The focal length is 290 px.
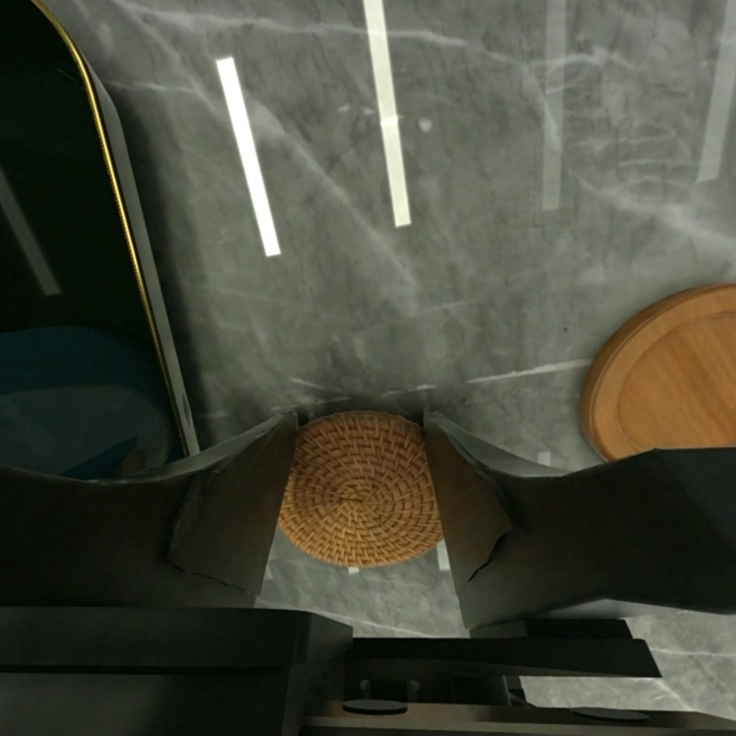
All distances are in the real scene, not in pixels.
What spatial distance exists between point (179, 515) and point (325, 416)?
8.3cm

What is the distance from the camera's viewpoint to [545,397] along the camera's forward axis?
0.14 m

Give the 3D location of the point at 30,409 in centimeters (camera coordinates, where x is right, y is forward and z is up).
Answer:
(-9.0, 7.7, -1.1)

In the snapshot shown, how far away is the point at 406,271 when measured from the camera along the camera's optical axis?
12.2 centimetres

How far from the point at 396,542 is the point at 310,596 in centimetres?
7.7

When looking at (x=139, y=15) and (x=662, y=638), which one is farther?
(x=662, y=638)

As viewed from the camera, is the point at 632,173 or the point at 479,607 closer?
the point at 479,607

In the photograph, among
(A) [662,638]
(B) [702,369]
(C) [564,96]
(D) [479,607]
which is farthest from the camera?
(A) [662,638]

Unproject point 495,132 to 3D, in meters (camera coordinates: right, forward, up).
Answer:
(0.045, 0.106, 0.084)

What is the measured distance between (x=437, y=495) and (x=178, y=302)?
0.14 meters

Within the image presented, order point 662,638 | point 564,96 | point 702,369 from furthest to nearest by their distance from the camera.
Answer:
point 662,638
point 702,369
point 564,96

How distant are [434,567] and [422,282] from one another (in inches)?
6.43

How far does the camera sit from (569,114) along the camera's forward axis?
10.3 centimetres

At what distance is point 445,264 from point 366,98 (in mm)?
64

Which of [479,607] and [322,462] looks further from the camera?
[322,462]

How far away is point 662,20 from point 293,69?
4.73 inches

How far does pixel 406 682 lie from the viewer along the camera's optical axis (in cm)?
7.2

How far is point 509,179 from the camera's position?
0.11m

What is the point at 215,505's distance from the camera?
0.07 metres

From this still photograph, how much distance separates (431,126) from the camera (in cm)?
10.6

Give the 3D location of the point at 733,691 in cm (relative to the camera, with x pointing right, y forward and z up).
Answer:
(24.9, 20.1, -22.1)

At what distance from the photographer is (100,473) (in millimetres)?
88

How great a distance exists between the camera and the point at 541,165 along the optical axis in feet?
0.36
